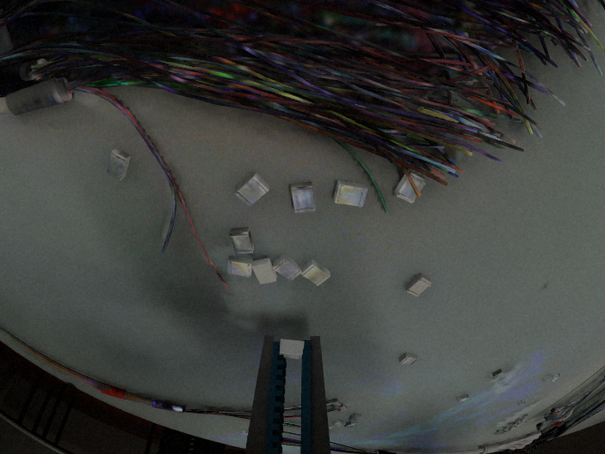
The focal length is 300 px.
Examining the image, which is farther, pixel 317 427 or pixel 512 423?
pixel 512 423

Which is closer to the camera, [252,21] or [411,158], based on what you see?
[252,21]

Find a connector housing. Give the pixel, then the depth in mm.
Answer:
(286, 349), 99 mm

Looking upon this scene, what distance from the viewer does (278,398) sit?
85 millimetres

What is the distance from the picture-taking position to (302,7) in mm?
56

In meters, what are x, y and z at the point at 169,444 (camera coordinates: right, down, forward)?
(-0.287, 0.461, 0.473)

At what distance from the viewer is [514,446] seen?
339 mm

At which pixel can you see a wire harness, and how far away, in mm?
[522, 7], 42 mm

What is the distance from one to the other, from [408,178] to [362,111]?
28mm

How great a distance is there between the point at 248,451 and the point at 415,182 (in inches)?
3.69

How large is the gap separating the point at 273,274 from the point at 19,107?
11.6 cm

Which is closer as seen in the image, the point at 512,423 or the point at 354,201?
the point at 354,201

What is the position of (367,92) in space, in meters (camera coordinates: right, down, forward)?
(0.015, -0.031, 0.063)

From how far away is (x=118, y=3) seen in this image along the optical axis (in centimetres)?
5.3

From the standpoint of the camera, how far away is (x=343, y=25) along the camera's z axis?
0.190 feet

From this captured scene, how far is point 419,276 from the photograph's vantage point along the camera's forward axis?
106 millimetres

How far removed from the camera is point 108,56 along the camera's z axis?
5.8 centimetres

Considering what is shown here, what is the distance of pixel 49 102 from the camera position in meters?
0.068

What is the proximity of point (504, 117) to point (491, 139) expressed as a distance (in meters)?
0.014
